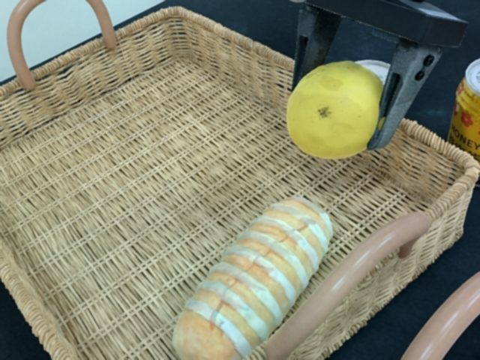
(1) Would the yellow fruit located at (345, 103) make it through a 100 millimeters-wide passage?
Solution: Yes
(2) Straight-line distance, the basket located at (168, 175) to the striped long bread located at (277, 254)?
Solution: 167 millimeters
(3) From the camera, how far is the yellow fruit located at (345, 103)?
Solution: 331 millimeters
(4) what is distance of the striped long bread located at (277, 254) to the camera
Solution: 344 millimeters
